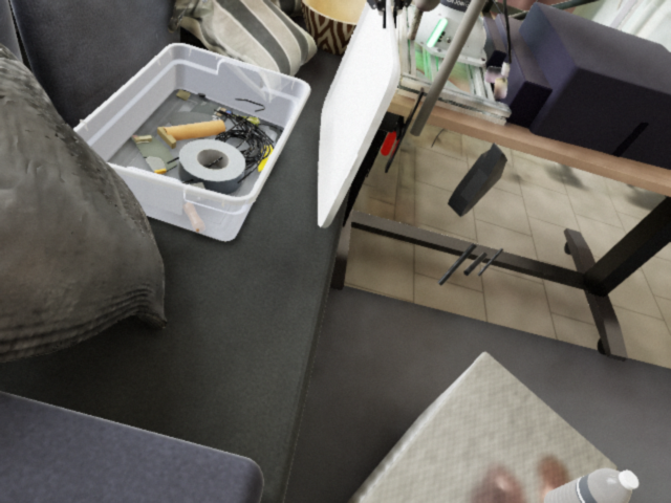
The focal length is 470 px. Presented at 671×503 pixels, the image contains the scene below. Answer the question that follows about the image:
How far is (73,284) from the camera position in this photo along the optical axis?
2.009 ft

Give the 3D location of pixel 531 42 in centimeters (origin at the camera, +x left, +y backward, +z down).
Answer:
(-51.6, -124.4, -55.1)

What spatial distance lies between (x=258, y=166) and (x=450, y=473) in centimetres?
82.0

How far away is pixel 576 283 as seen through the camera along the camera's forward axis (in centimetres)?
187.1

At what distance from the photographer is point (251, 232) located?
1090 mm

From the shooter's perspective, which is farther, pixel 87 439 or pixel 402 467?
pixel 402 467

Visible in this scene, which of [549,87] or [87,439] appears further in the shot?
[549,87]

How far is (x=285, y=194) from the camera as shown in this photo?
1208 millimetres

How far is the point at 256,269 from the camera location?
1.02 m

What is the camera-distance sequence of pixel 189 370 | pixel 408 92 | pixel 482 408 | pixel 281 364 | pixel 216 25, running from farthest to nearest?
1. pixel 216 25
2. pixel 408 92
3. pixel 482 408
4. pixel 281 364
5. pixel 189 370

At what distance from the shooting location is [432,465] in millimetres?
907

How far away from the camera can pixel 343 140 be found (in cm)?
109.7

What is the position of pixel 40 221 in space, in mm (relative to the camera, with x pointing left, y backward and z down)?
(366, -585, -37)

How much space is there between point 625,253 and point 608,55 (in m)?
0.84

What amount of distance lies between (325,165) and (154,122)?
1.524 feet

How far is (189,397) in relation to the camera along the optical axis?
80.4 cm

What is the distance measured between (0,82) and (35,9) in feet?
1.32
